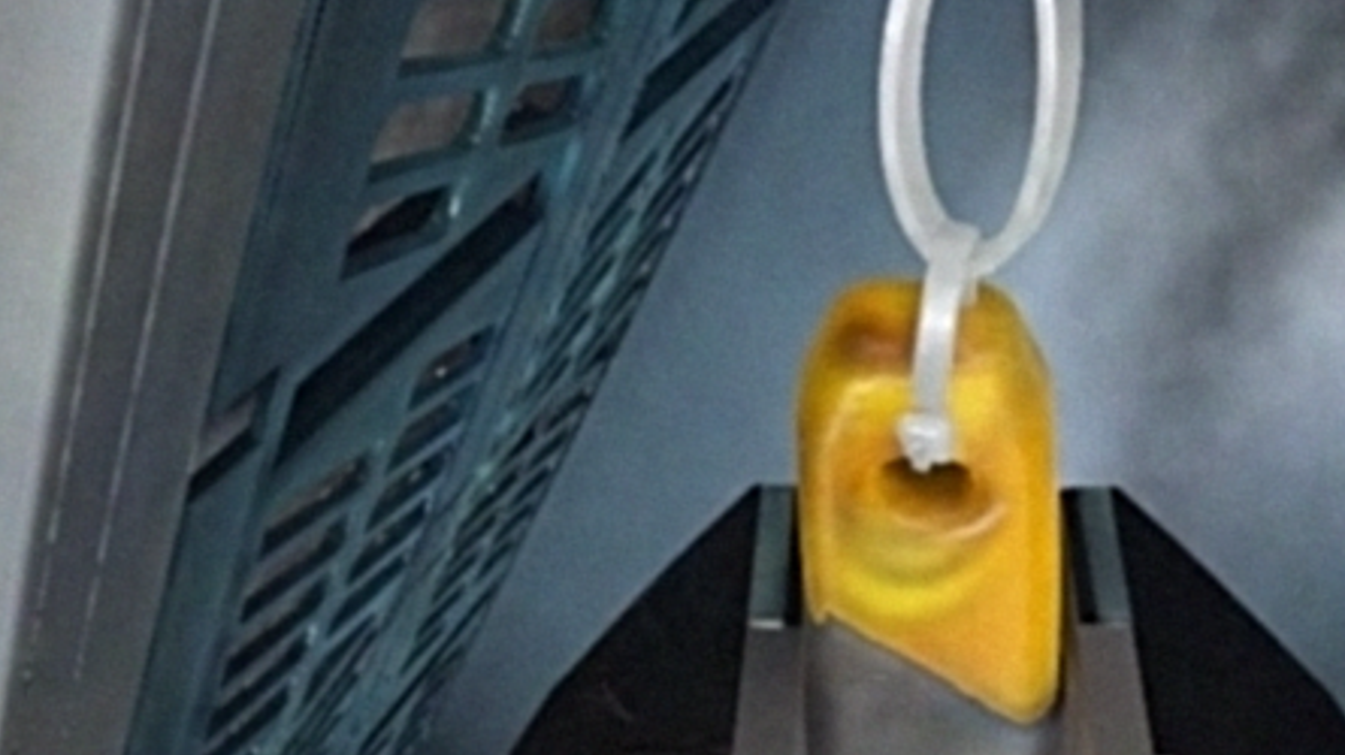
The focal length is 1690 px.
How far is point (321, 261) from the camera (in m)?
0.111
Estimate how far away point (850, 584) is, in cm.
12.8
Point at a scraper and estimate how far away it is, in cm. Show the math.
Position in the image: (956, 406)
Endpoints: (797, 487), (1057, 490)
Apparent size = √((1057 − 797)² + (490 − 487)²) = 260 px
Physical size ≈ 1.9 cm
Depth = focal length × physical size ÷ apparent size = 1690 × 1.9 ÷ 260 = 12.3 cm
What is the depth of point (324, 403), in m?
0.133
